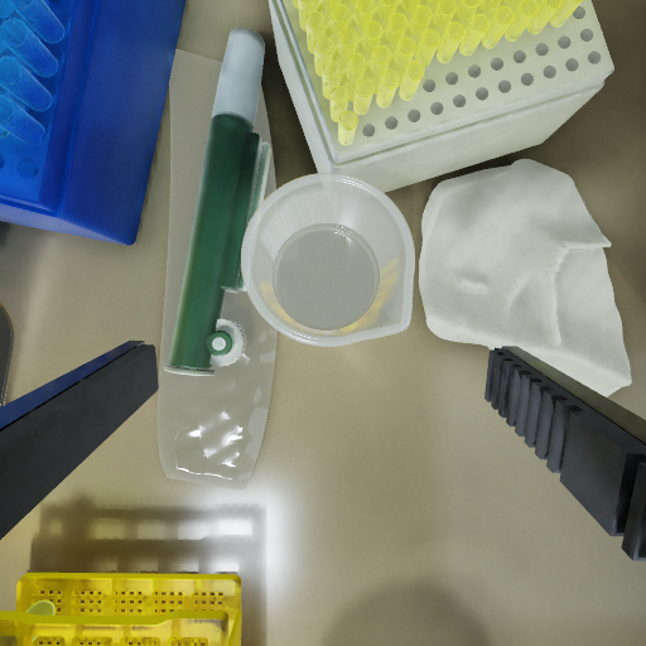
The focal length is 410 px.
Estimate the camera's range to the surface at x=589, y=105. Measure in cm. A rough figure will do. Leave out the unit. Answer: 21
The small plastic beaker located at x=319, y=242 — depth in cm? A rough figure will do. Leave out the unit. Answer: 20
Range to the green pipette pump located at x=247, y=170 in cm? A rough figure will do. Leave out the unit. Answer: 19
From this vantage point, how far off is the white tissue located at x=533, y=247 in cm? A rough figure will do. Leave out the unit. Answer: 20
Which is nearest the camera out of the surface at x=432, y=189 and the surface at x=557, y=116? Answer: surface at x=557, y=116
